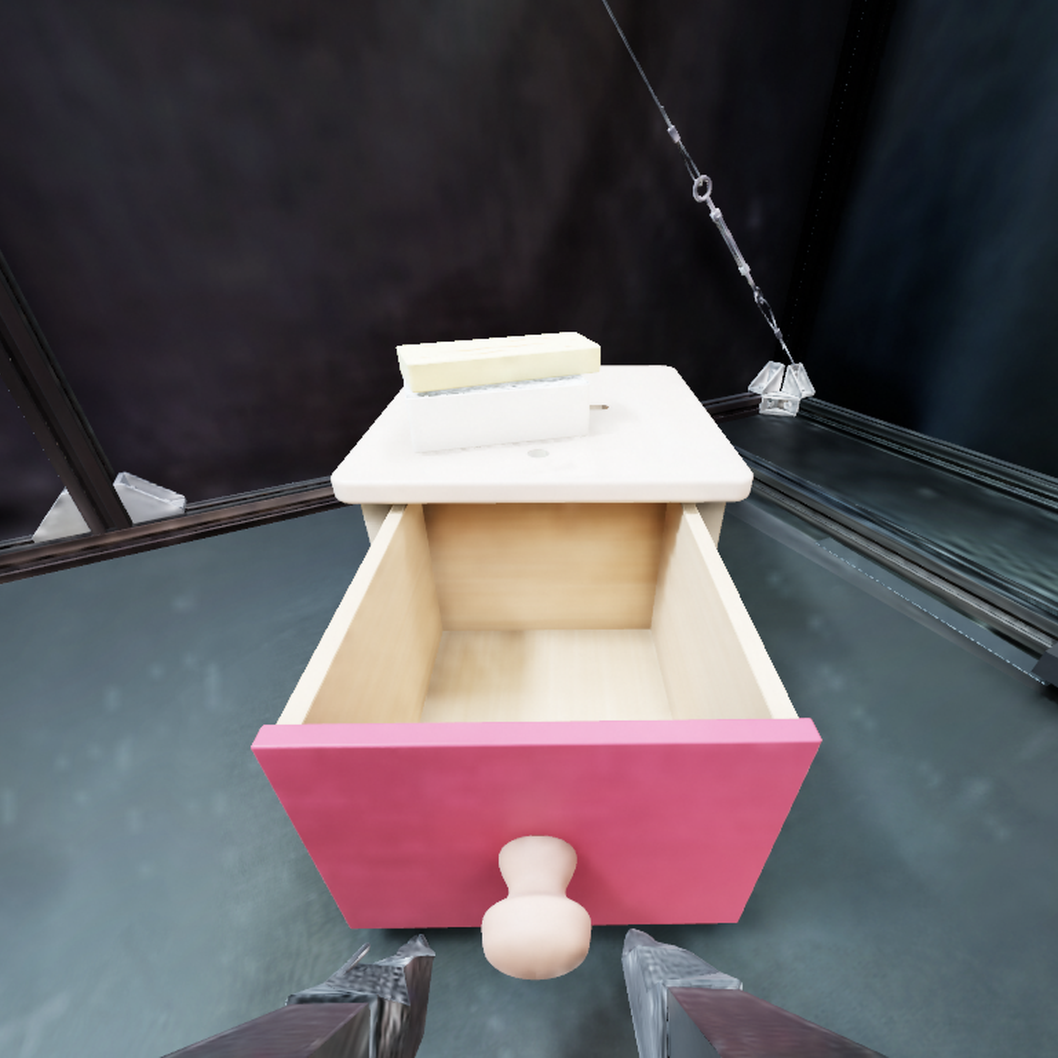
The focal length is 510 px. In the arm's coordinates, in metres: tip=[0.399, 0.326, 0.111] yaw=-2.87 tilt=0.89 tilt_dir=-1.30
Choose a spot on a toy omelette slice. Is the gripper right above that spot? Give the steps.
Toy omelette slice: at (525, 357)
Going straight down, the gripper lands at: (531, 978)
Gap right in the image ≈ -0.006 m
Gap up in the image ≈ 0.152 m
Image right, in the arm's axes = (cos(yaw), sin(yaw)) = (cos(-2.87), sin(-2.87)) = (-0.963, -0.268)
Image up, in the arm's axes = (-sin(yaw), cos(yaw)) = (0.268, -0.963)
Move = gap right · image right + gap up · image up = -0.006 · (-0.963, -0.268) + 0.152 · (0.268, -0.963) = (0.047, -0.145) m
New position = tip + move = (0.399, 0.326) + (0.047, -0.145) = (0.446, 0.181) m
Length of the move = √(0.047² + (-0.145)²) = 0.152 m
Lined up (within 0.02 m)? 0.152 ≥ 0.02, so no
